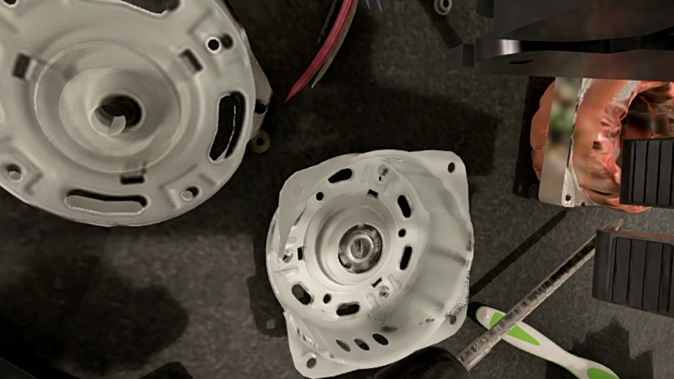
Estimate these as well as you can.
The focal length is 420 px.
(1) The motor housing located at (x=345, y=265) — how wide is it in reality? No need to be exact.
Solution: 8 centimetres
